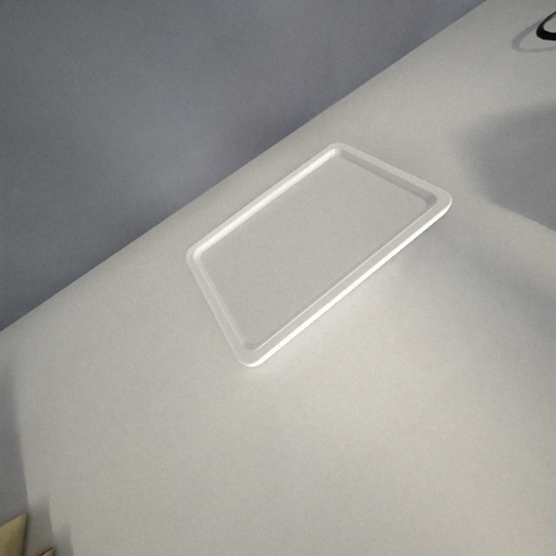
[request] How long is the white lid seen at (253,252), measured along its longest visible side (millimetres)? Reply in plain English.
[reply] The actual length of the white lid seen at (253,252) is close to 322 mm.
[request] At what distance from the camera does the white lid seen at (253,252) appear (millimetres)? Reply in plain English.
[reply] Relative to the camera, the white lid seen at (253,252) sits at a depth of 241 mm.
